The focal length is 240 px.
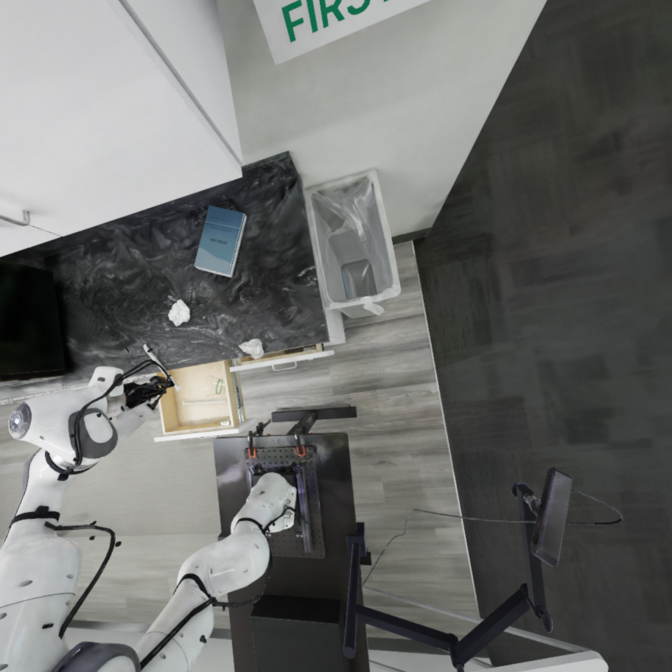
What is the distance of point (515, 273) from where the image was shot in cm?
158.9

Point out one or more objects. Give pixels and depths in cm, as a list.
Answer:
- lined trash bin (349,231): 130.7 cm
- black desk (320,585): 93.5 cm
- blue book (209,253): 91.0 cm

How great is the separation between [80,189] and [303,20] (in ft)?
1.426

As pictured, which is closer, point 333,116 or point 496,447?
point 333,116

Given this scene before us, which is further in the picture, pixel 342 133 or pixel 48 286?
pixel 48 286

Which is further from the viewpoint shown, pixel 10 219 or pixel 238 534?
pixel 238 534

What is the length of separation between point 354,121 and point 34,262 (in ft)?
4.917

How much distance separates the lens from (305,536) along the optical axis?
0.916 m

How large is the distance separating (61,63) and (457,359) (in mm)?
1778

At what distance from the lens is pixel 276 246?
2.960 ft

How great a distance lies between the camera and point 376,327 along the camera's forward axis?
1.692 metres

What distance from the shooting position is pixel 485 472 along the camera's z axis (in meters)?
1.548

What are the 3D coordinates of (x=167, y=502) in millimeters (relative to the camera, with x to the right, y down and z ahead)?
(-1388, 1394, 1857)

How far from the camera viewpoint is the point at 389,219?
54.04 inches

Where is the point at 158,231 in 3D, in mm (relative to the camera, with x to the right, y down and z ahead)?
(-720, -410, 979)

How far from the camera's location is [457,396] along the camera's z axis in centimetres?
159.5

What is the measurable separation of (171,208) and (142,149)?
712 mm

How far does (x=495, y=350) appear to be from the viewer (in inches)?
62.21
